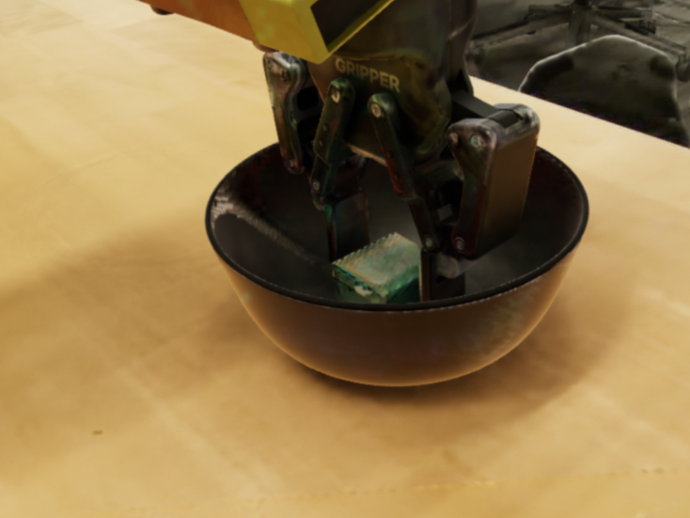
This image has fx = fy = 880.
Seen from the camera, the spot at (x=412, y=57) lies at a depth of 31.8 cm.
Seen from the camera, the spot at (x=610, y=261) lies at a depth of 45.4 cm.
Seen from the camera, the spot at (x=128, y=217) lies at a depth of 52.8 cm.
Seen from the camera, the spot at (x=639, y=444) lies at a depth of 34.4 cm.
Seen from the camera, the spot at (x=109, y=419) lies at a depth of 37.6 cm.
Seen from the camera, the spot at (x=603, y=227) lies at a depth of 48.4 cm.
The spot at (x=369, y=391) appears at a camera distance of 38.1 cm.
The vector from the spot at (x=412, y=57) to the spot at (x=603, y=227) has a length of 21.1 cm.
